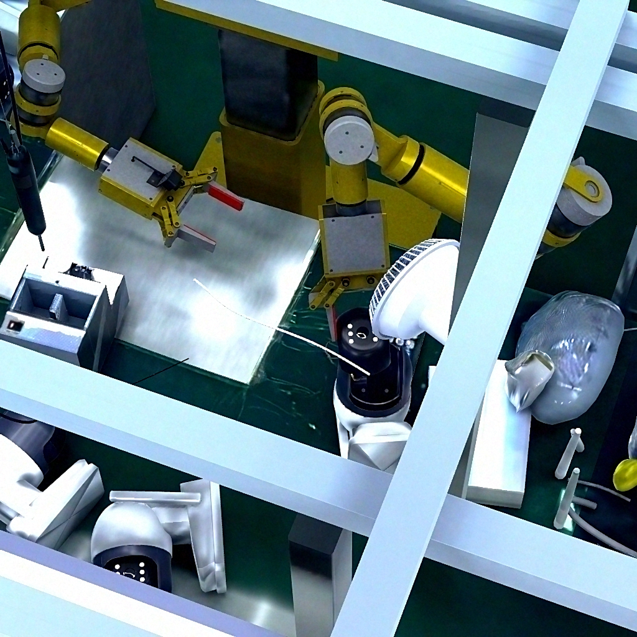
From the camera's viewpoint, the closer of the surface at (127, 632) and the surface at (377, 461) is the surface at (127, 632).
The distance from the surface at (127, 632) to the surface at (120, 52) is 233 centimetres.
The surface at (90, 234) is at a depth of 267 centimetres.
